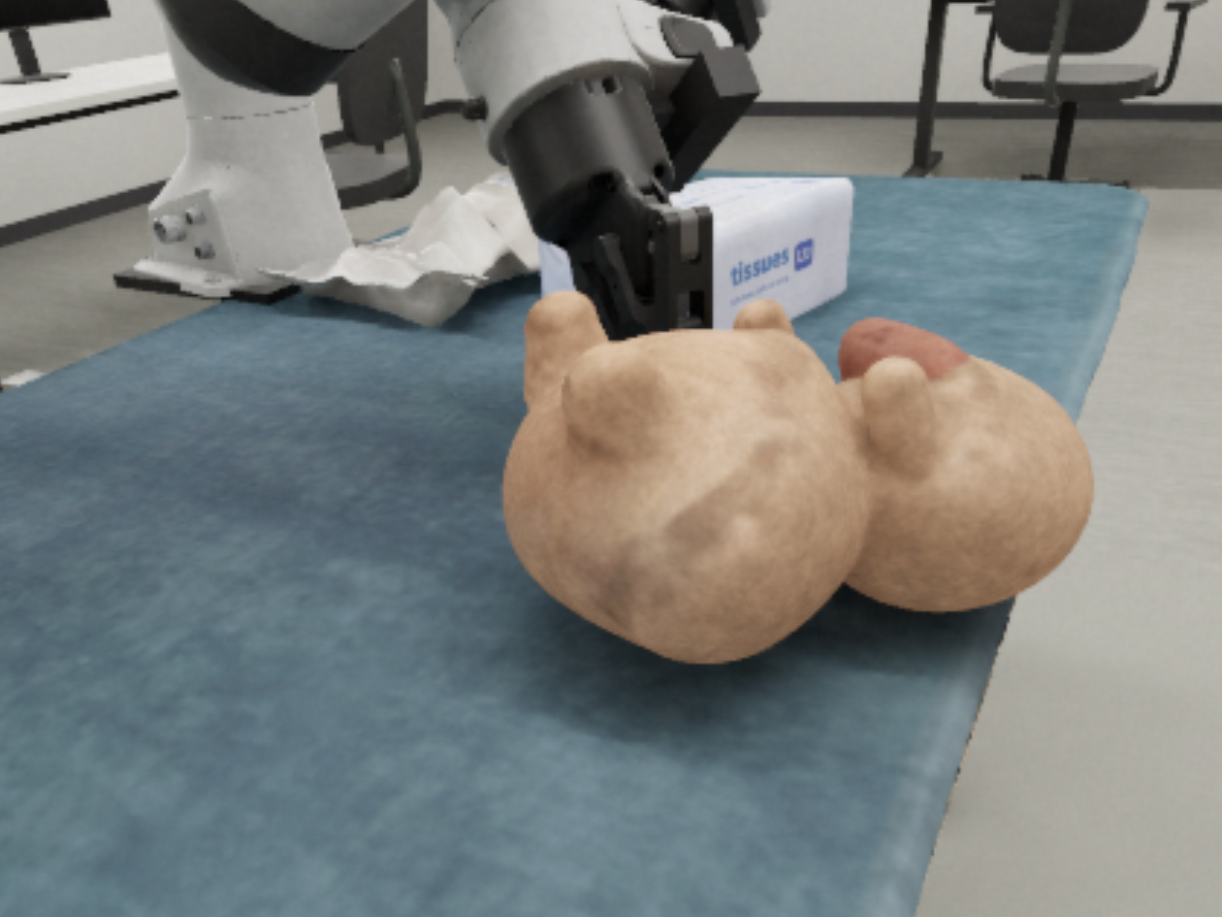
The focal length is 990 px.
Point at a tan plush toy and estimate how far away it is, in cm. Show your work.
Position in the image: (897, 475)
Edges: (504, 471), (1093, 497)
Size in pixels = sqrt((1093 - 504)**2 + (497 - 471)**2) = 590 px
True size ~ 22.3 cm
Depth = focal length * true size / size in pixels = 990 * 22.3 / 590 = 37.4 cm
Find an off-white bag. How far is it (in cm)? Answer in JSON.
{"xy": [414, 275], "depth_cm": 77.5}
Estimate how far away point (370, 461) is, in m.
0.591
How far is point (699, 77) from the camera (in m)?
0.476
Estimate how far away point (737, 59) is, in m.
0.475
